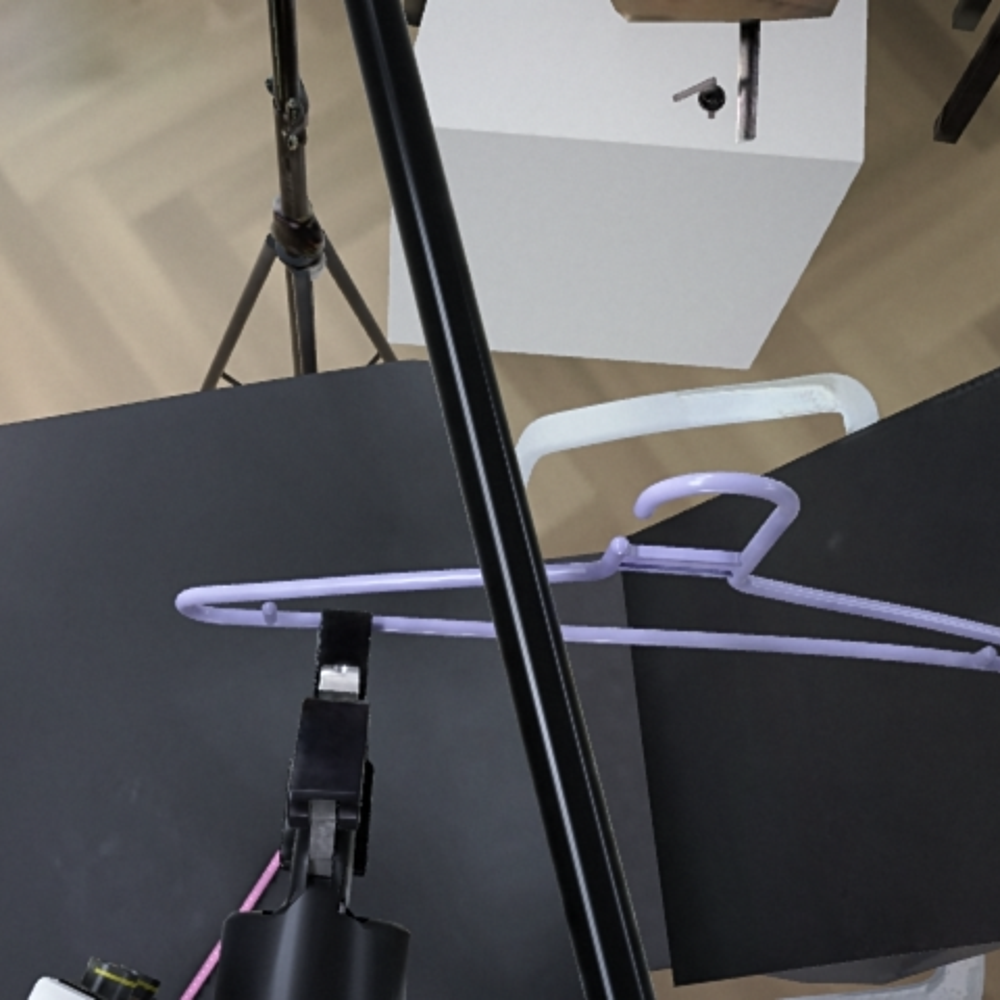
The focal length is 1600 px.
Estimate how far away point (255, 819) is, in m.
1.247
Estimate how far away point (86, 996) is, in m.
0.578
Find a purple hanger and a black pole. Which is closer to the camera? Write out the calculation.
Purple hanger: at (730, 482), depth ≈ 50.8 cm
Black pole: at (467, 378), depth ≈ 56.3 cm
Comparison: 50.8 < 56.3
Closer: purple hanger
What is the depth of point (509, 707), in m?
1.294
